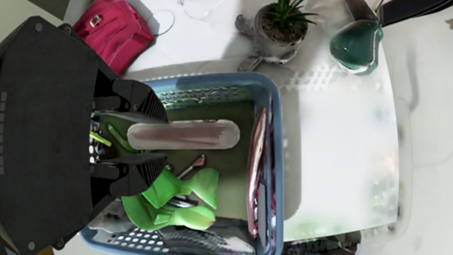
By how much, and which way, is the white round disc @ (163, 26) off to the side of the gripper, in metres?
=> 0.061 left
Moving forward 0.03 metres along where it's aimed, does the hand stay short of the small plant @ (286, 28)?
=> Yep
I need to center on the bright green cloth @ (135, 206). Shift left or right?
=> left
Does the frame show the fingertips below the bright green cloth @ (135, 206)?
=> Nope
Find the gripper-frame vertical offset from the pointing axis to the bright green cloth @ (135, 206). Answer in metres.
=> 0.082 down
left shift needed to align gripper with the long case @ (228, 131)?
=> Nope
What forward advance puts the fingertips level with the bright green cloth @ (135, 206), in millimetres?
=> 43
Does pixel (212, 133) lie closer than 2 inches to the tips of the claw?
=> Nope
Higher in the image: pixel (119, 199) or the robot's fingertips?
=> The robot's fingertips
